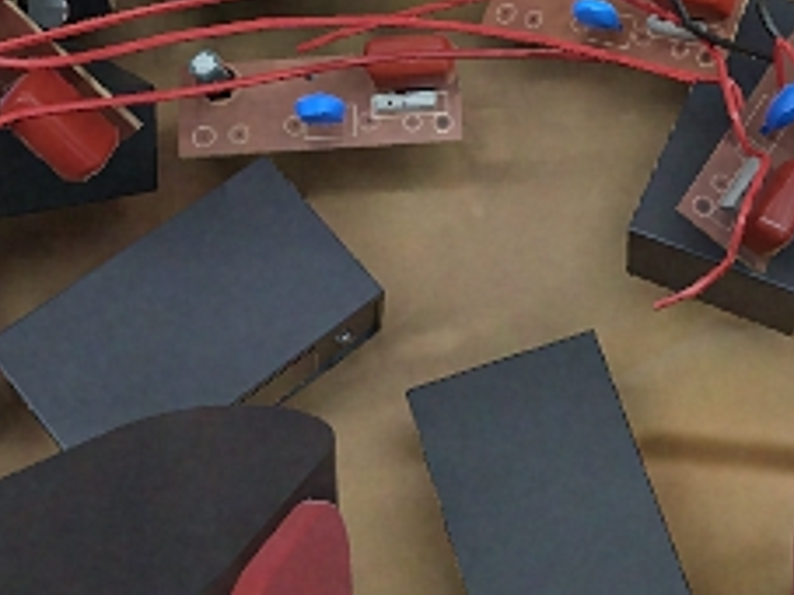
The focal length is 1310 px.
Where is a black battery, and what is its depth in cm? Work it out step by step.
Pixel: (592, 565)
Opposite edges: (458, 564), (657, 498)
Apparent size = sqrt((657 - 458)^2 + (564 - 498)^2) = 210 px
Actual size: about 2.8 cm
Depth = focal length * actual size / apparent size = 1310 * 2.8 / 210 = 17.5 cm
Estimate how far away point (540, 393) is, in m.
0.183
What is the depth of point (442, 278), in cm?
20.9
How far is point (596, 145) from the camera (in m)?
0.218
